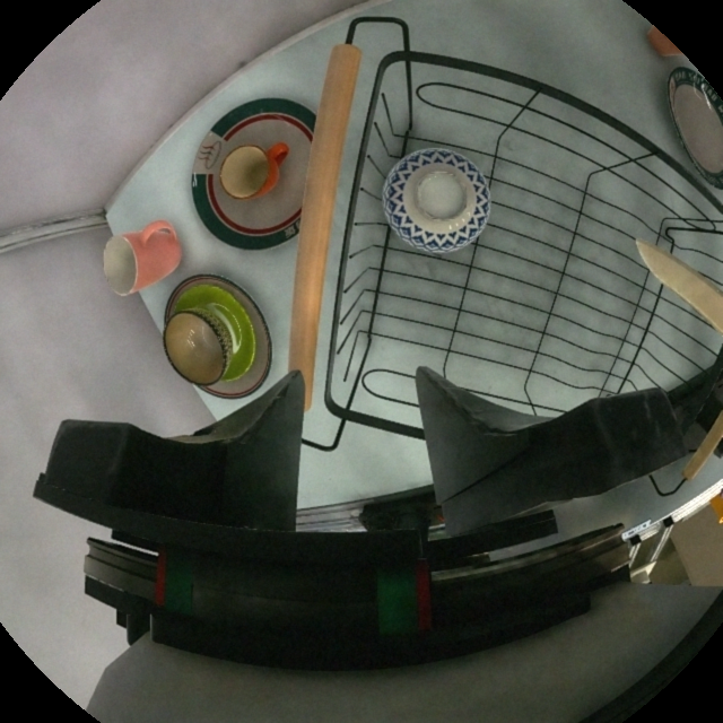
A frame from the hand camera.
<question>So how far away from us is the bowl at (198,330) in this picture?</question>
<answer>Its depth is about 41.5 centimetres.</answer>
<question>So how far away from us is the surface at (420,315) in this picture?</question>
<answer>Its depth is about 37.6 centimetres.</answer>
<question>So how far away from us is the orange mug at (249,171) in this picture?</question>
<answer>Its depth is about 31.0 centimetres.</answer>
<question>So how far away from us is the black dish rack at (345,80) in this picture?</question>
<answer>Its depth is about 12.0 centimetres.</answer>
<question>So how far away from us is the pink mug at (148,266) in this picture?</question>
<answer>Its depth is about 31.4 centimetres.</answer>
